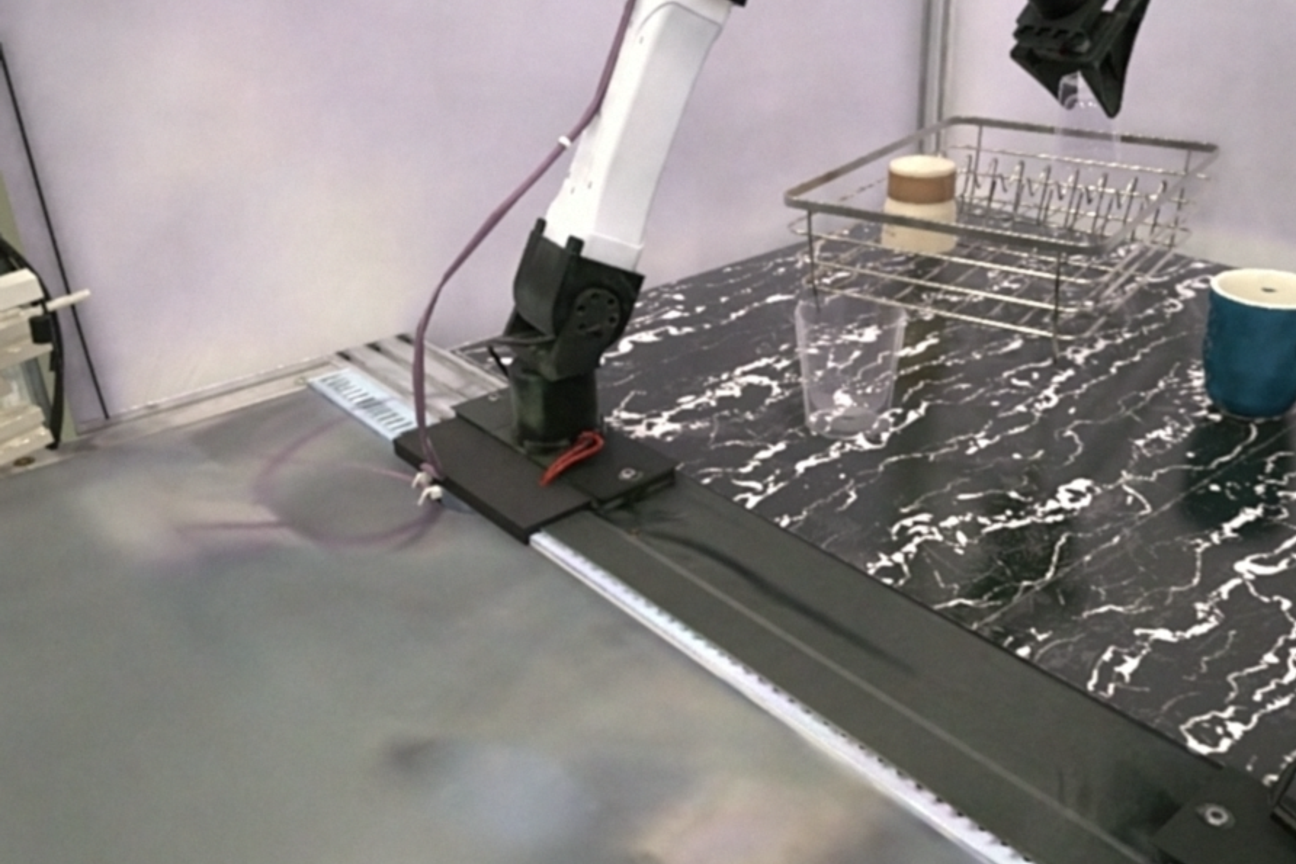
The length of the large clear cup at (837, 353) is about 11.6 centimeters.
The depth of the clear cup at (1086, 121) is 105.4 centimeters.
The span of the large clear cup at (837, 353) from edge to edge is 7.2 centimeters.
